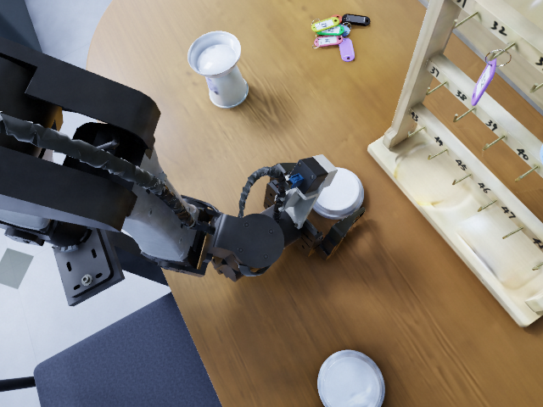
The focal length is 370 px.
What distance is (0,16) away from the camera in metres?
1.37

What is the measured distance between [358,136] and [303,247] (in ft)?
0.67

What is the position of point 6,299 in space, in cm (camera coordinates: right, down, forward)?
(-91.5, 33.3, 128.5)

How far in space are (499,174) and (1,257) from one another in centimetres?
155.0

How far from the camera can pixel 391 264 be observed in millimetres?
513

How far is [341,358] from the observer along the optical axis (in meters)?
0.46

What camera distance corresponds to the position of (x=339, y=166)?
0.57 m

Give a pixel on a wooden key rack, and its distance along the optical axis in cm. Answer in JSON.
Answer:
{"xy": [478, 232], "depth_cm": 49.6}

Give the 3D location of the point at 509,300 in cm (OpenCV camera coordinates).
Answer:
(29.2, 11.9, 46.3)

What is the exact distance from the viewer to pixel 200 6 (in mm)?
732

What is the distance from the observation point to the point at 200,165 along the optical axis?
0.61 meters

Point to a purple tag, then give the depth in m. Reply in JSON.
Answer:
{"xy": [489, 69], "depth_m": 0.308}

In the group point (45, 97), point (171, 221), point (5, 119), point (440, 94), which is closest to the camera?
point (5, 119)

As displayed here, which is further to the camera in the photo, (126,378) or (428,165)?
(126,378)

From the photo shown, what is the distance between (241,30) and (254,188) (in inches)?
12.62

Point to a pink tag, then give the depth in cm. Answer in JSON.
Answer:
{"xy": [325, 43], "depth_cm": 65.4}

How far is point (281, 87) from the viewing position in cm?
63.9

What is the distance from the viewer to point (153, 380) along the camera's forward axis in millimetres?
749

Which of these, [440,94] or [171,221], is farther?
[440,94]

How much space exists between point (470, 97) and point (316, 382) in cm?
37.3
